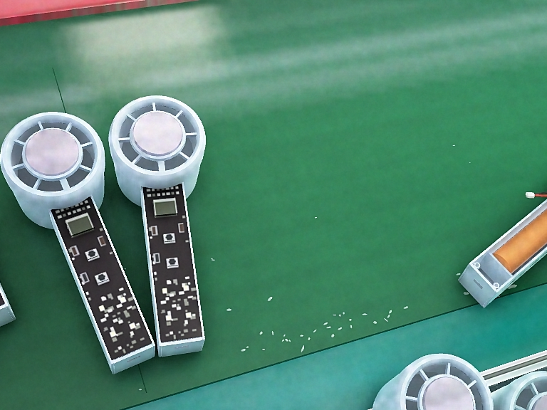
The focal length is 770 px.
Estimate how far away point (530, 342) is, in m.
0.519
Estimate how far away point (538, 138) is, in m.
0.606
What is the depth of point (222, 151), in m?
0.544
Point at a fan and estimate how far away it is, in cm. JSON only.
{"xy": [46, 167], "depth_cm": 44.0}
